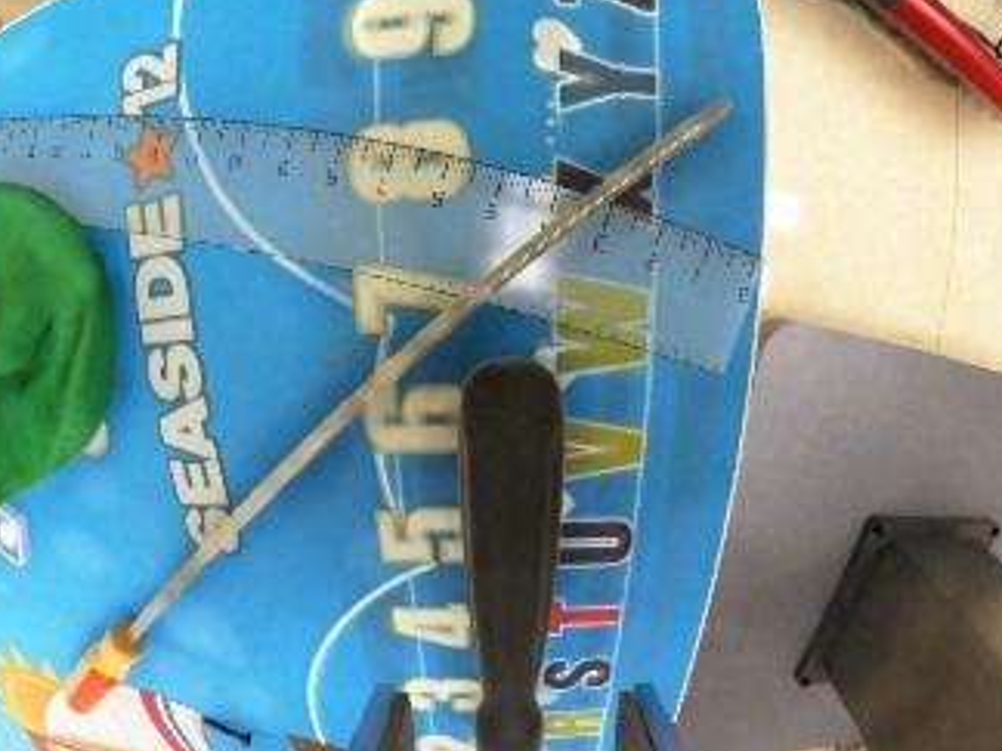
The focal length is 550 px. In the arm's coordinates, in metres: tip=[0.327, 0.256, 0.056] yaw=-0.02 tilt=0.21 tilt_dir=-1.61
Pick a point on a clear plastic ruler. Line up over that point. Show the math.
Clear plastic ruler: at (177, 168)
Going straight down, the gripper lands at: (513, 673)
Error right in the image: about -0.066 m
Error up in the image: about 0.108 m
Image right, in the arm's axes = (cos(yaw), sin(yaw)) = (cos(-0.02), sin(-0.02)) = (1.000, -0.020)
Image up, in the arm's axes = (-sin(yaw), cos(yaw)) = (0.020, 1.000)
Move = error right * image right + error up * image up = -0.066 * (1.000, -0.020) + 0.108 * (0.020, 1.000) = (-0.064, 0.109) m
New position = tip + move = (0.327, 0.256) + (-0.064, 0.109) = (0.263, 0.365) m
Distance to move = sqrt((-0.064)^2 + 0.109^2) = 0.126 m
Lined up before the move (within 0.02 m)? 0.126 >= 0.02, so no
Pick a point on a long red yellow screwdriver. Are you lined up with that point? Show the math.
Long red yellow screwdriver: at (91, 681)
Going straight down, the gripper lands at: (513, 673)
Error right in the image: about -0.132 m
Error up in the image: about -0.026 m
Image right, in the arm's axes = (cos(yaw), sin(yaw)) = (cos(-0.02), sin(-0.02)) = (1.000, -0.020)
Image up, in the arm's axes = (-sin(yaw), cos(yaw)) = (0.020, 1.000)
Move = error right * image right + error up * image up = -0.132 * (1.000, -0.020) + (-0.026) * (0.020, 1.000) = (-0.133, -0.023) m
New position = tip + move = (0.327, 0.256) + (-0.133, -0.023) = (0.194, 0.233) m
Distance to move = sqrt((-0.133)^2 + (-0.023)^2) = 0.135 m
Lined up (within 0.02 m)? 0.135 >= 0.02, so no
